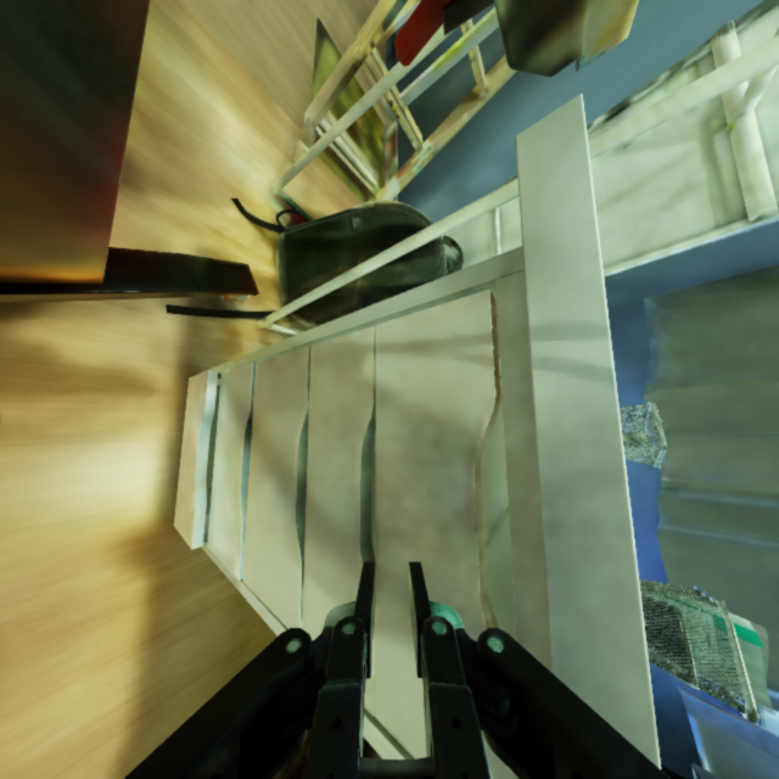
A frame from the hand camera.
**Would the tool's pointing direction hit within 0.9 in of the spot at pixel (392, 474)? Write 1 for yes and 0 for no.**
0

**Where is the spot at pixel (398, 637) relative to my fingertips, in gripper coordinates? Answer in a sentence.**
In the tool frame, the offset from the fingertips to the spot at pixel (398, 637) is 0.2 in right, 2.9 in down and 2.1 in forward.

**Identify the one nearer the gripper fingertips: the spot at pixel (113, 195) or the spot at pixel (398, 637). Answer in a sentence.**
The fingertips lie closer to one of the spot at pixel (113, 195) and the spot at pixel (398, 637): the spot at pixel (398, 637).

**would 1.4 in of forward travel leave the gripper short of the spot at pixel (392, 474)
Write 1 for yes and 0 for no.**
1

